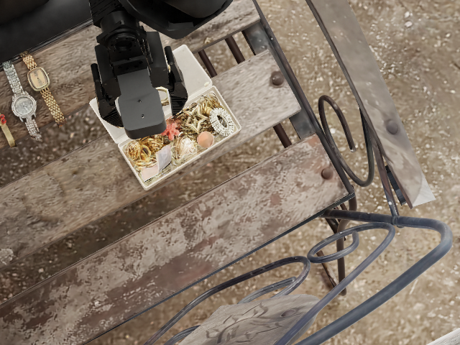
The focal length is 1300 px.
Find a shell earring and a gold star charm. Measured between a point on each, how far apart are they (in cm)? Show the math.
Shell earring: at (190, 144), depth: about 173.5 cm
Gold star charm: at (191, 126), depth: about 173.4 cm
Offset in the image plane: about 2.5 cm
Depth offset = 173.5 - 173.4 = 0.1 cm
Distance = sqrt(offset in the image plane^2 + depth offset^2) = sqrt(2.5^2 + 0.1^2) = 2.5 cm
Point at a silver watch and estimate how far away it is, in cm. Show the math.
Pixel: (22, 107)
Edge pixels: (12, 103), (33, 99)
Apparent size = sqrt((33 - 12)^2 + (103 - 99)^2) = 21 px
Actual size: about 2.9 cm
Depth = focal length * actual size / apparent size = 1300 * 2.9 / 21 = 179.5 cm
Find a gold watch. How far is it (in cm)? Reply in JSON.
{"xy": [39, 74], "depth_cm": 174.4}
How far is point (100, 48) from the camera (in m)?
1.57
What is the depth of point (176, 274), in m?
1.72
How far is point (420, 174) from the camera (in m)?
1.56
